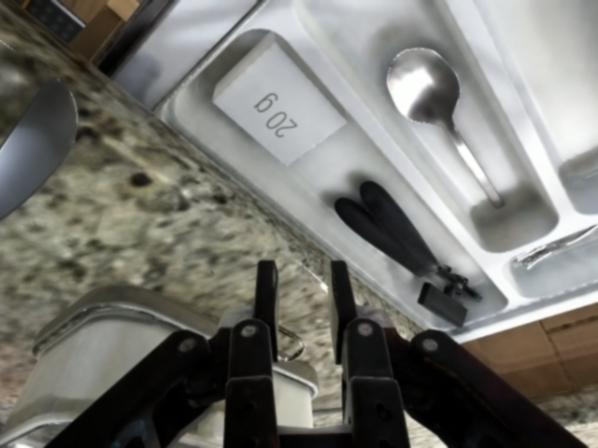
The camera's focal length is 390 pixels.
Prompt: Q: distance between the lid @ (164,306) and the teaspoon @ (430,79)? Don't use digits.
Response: two hundred eight millimetres

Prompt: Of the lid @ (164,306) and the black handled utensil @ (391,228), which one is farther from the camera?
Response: the black handled utensil

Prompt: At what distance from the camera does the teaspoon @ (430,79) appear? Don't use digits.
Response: two hundred forty-one millimetres

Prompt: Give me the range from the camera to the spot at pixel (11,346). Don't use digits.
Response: two hundred seventy millimetres

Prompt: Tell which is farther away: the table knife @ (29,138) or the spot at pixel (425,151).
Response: the spot at pixel (425,151)

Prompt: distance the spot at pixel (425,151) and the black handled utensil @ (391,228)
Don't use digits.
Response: sixty-seven millimetres

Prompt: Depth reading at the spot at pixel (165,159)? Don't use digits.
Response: one hundred sixty-two millimetres

